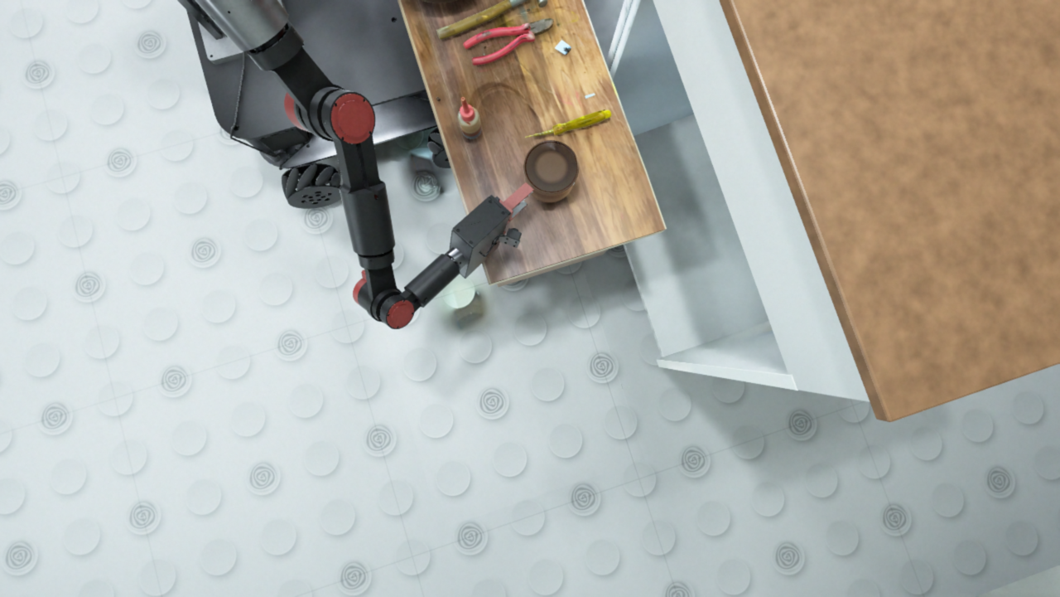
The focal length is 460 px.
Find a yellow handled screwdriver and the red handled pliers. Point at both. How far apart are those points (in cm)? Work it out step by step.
Yellow handled screwdriver: at (570, 125), depth: about 87.8 cm
Red handled pliers: at (537, 28), depth: about 90.0 cm
Gap in the image plane: about 20.7 cm
Depth gap = 90.0 - 87.8 = 2.2 cm
Total distance = sqrt(gap in the image plane^2 + depth gap^2) = sqrt(20.7^2 + 2.2^2) = 20.8 cm
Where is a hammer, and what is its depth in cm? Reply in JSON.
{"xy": [466, 21], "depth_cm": 89.0}
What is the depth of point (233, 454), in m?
1.26
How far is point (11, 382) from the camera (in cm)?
126.4
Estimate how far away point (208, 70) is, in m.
1.04
